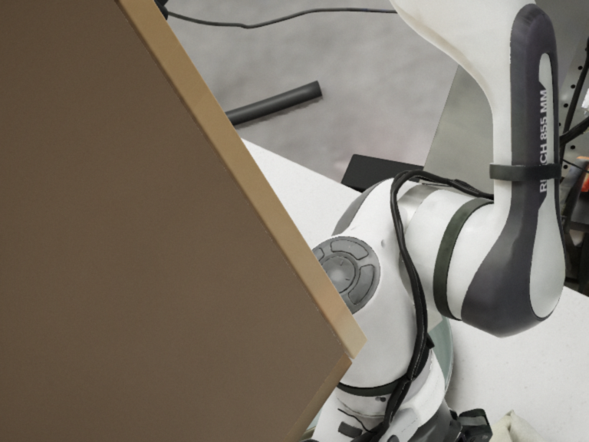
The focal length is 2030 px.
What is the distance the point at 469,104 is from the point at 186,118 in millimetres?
1102

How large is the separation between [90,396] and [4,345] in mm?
98

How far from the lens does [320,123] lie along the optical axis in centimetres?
332.7

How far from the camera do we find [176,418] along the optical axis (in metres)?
1.313

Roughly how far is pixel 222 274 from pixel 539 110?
0.360 metres

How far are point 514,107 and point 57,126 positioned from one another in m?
0.516

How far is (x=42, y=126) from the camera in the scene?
110.4cm

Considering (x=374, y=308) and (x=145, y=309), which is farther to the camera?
(x=374, y=308)

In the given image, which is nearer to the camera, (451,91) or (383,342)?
(383,342)

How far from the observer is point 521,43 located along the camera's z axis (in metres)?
1.524

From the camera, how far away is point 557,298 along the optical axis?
1.592 meters

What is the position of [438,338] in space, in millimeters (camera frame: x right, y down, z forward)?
(143, 116, 2018)

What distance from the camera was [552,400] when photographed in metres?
1.957

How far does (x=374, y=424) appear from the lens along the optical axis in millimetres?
1630

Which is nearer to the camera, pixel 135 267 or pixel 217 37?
pixel 135 267

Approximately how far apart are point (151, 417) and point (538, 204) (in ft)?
1.338

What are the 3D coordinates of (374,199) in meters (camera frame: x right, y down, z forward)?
(0.064, -0.017, 1.621)

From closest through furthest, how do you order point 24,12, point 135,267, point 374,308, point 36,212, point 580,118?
point 24,12 < point 36,212 < point 135,267 < point 374,308 < point 580,118

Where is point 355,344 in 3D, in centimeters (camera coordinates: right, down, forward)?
(4.4, 8.9, 145.9)

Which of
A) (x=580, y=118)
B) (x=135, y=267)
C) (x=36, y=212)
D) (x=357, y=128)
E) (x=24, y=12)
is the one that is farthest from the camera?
(x=357, y=128)

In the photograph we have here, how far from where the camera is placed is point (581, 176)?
2131 millimetres

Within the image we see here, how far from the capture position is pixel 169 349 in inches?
50.31

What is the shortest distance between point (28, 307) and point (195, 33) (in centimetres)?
239.3
